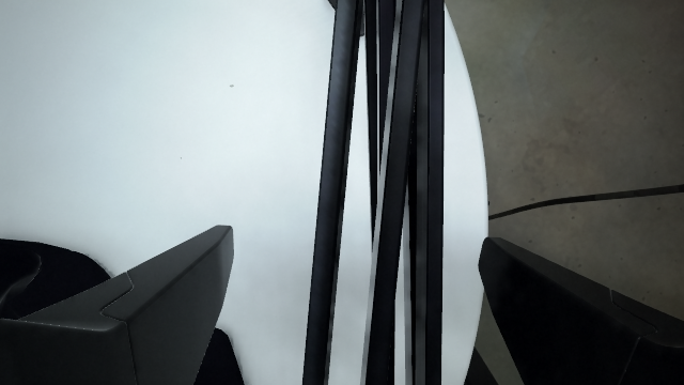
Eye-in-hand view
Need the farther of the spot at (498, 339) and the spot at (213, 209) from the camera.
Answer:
the spot at (498, 339)
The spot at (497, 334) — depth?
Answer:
102.4 centimeters
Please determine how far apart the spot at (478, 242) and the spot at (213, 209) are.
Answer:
21.1 centimeters
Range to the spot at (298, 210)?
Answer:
32.8 centimeters
